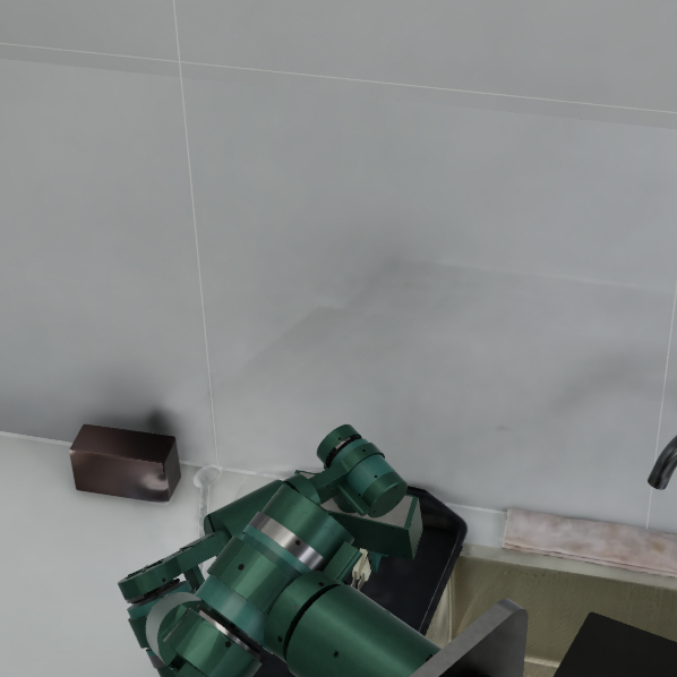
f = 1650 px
Roughly how far is the clear plastic spoon @ x=205, y=474 from the pink cloth @ x=611, y=541 in the actual scene? Measure in m. Answer: 0.57 m
So which is further, the grey tap @ x=657, y=478 or the clear plastic spoon @ x=205, y=474? Answer: the clear plastic spoon
Tell me how far into the scene the pink cloth @ x=611, y=541 sits, measured from the camera. Measure in m. Answer: 2.18 m
Judging from the image, how far is the dark brown box @ x=111, y=462 from the grey tap @ x=657, y=478? Measure in m. Answer: 0.76 m
Find the depth of the dark brown box @ x=111, y=462. Measure in m. Answer: 2.24 m
I need to know if the point at x=341, y=240 is closer than 4 m to the camera. True or false? Answer: true
Please compute the straight-line distance between the point at x=305, y=337 and the point at x=10, y=20. Measure in m. Answer: 0.54 m
Checking: how far is the point at x=305, y=337 from my camera right now? Measure in m. Answer: 2.14 m
